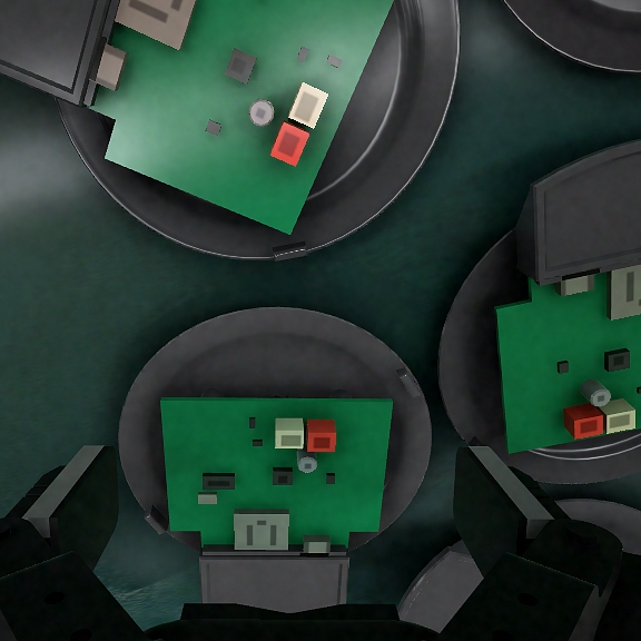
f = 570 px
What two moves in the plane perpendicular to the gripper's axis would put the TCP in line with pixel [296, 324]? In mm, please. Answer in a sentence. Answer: Move the gripper 3 mm to the right and 38 mm up.
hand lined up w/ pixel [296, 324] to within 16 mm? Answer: No.
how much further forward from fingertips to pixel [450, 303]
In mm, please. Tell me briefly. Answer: Around 12 mm forward.
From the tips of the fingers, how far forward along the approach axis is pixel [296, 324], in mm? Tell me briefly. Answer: Something like 6 mm.
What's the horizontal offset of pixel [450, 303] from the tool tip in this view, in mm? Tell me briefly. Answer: I'd say 44 mm to the right.
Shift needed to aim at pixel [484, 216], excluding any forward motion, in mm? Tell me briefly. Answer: Translate 50 mm to the right and 66 mm up.
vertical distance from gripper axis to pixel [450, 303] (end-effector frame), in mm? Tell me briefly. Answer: Shift 43 mm up to line up.
